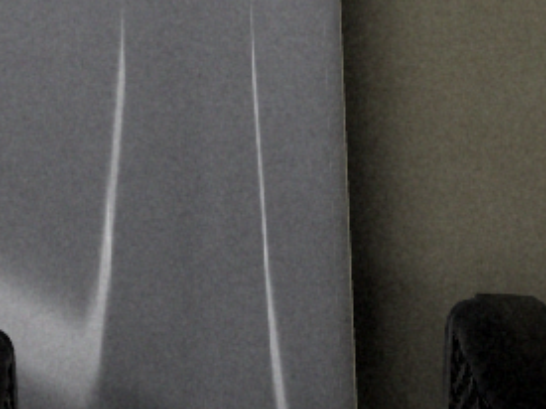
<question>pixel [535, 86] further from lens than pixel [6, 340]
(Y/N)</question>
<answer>Y</answer>
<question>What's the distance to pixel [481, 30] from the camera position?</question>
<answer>Roughly 14.5 cm.</answer>
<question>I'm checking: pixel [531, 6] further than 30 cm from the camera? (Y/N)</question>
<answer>N</answer>
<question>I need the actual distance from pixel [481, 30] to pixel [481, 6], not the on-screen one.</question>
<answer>The distance is about 0.2 cm.</answer>
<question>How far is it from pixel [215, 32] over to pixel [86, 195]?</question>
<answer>approx 1.8 cm</answer>
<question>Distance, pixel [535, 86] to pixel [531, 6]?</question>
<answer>They're about 0.7 cm apart.</answer>
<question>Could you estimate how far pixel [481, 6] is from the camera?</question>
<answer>14.5 cm, roughly.</answer>
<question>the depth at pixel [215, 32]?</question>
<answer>Somewhere near 13.7 cm.</answer>
